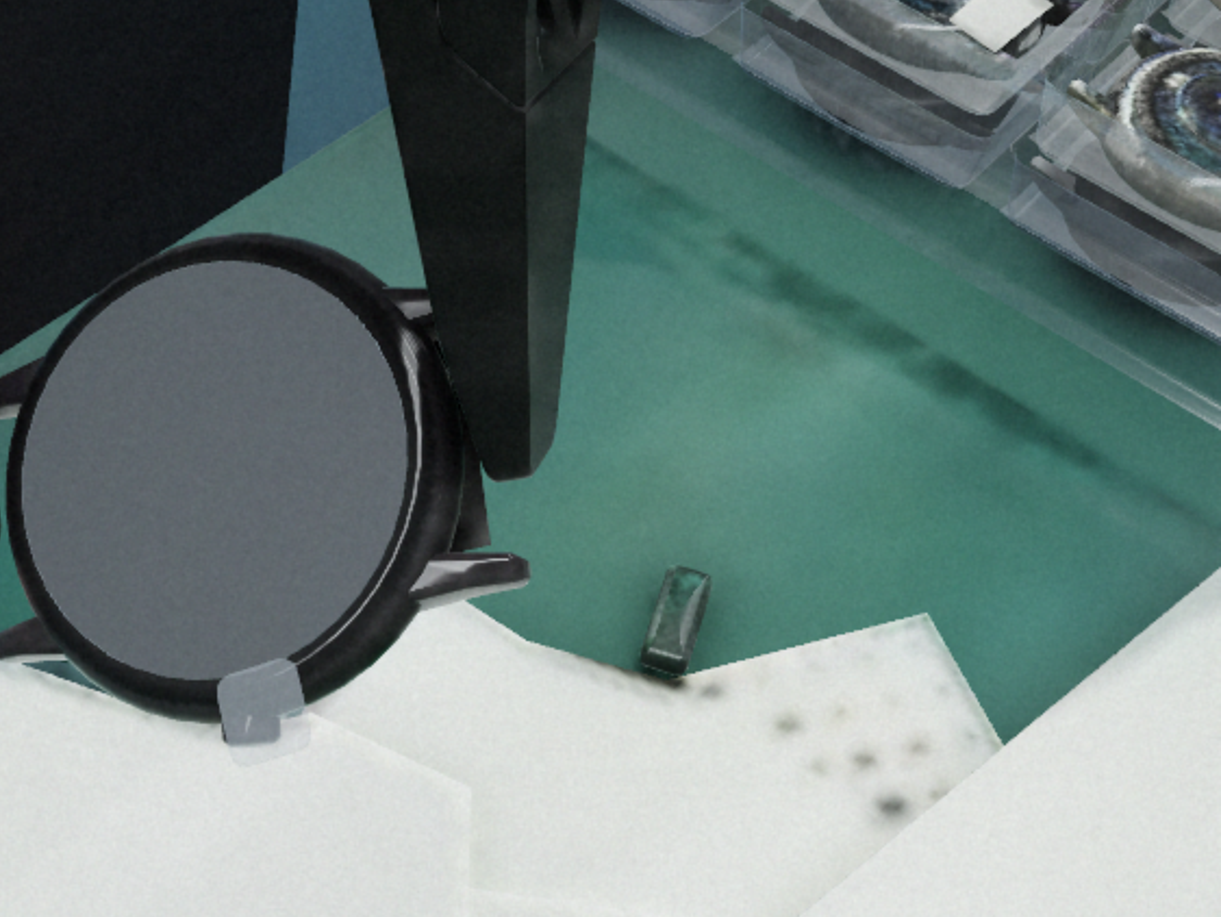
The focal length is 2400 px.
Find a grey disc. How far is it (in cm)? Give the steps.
Location: (253, 468)
Endpoints: (134, 667), (294, 273)
Span in the image = √((294 - 134)² + (667 - 273)²) = 425 px
Actual span ≈ 3.9 cm
Distance = focal length × actual span / span in the image = 2400 × 3.9 / 425 = 22.0 cm
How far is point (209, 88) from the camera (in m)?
0.699
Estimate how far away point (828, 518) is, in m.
0.409
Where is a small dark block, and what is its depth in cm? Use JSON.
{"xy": [685, 583], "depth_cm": 39.0}
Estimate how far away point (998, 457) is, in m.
0.422
